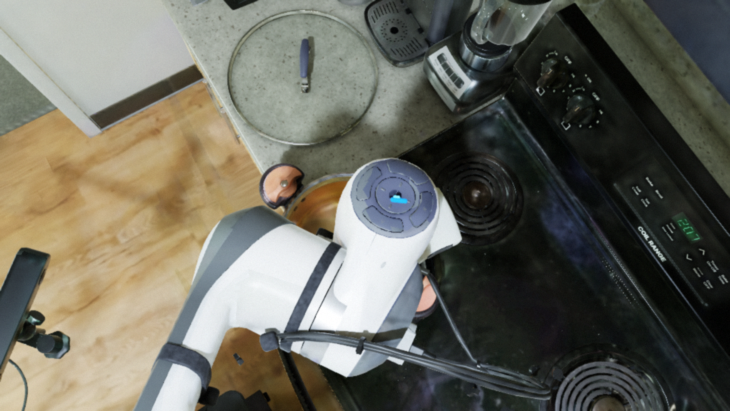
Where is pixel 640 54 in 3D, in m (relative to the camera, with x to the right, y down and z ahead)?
(0.446, -0.244, 0.976)

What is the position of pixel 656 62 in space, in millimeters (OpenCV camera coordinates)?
(462, -226, 952)

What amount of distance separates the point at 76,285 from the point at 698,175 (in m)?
1.842

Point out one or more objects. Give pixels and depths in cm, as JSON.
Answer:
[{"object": "glass lid", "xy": [312, 103], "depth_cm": 121.8}, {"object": "stove knob", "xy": [552, 68], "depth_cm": 95.4}, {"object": "pot", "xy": [280, 192], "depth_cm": 97.2}, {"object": "coffee maker drip tray", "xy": [384, 21], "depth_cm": 128.2}]

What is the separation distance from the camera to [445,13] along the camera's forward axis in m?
1.166

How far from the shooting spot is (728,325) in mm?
909

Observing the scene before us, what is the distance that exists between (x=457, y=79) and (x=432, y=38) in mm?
136

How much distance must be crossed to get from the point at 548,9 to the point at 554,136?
24.2 centimetres

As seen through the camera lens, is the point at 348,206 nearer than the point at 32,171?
Yes

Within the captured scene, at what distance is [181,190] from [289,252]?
171.0 centimetres

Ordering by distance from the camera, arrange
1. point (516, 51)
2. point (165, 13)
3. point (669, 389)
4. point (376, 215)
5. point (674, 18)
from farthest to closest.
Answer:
point (165, 13) > point (516, 51) > point (669, 389) > point (376, 215) > point (674, 18)

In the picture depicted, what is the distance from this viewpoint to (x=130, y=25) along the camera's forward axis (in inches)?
69.45

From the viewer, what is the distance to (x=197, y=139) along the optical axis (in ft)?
7.028

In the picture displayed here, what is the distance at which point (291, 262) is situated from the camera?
1.563ft

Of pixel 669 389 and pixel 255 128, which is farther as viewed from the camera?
pixel 255 128

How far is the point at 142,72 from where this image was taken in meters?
1.988

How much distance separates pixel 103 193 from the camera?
2.076 meters

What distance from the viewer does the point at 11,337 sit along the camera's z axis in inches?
25.76
